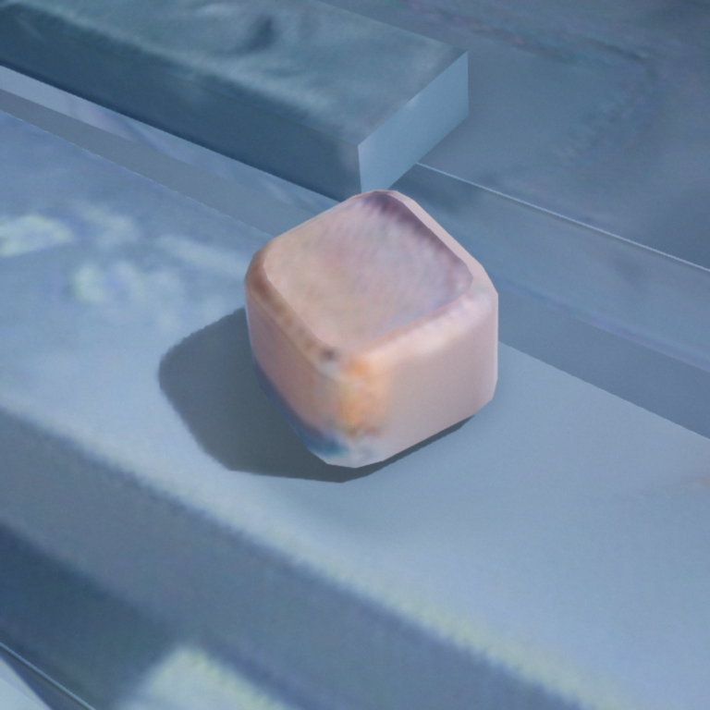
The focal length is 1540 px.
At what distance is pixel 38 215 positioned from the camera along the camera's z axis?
40.4 cm

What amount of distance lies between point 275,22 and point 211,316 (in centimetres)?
10.1

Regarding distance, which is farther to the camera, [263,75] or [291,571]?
[263,75]

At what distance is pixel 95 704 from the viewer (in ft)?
0.959

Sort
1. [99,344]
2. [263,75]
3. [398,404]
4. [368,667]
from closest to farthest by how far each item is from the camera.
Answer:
[368,667], [398,404], [99,344], [263,75]

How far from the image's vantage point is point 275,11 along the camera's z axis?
17.00 inches

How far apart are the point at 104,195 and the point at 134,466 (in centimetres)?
10.0

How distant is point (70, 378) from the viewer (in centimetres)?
35.8

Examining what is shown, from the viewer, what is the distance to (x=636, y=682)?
0.948 feet

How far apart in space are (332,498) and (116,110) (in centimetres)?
16.1

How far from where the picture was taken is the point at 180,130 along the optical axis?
0.424 metres

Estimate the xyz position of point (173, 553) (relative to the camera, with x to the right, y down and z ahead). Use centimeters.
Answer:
(-3.7, 4.1, 31.8)

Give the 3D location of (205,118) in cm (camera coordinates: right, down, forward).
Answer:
(-4.0, -6.3, 41.4)

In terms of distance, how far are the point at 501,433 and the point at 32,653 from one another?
110 millimetres

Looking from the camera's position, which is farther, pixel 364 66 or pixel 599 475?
pixel 364 66

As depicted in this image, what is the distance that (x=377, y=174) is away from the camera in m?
0.397

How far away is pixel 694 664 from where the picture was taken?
0.291m
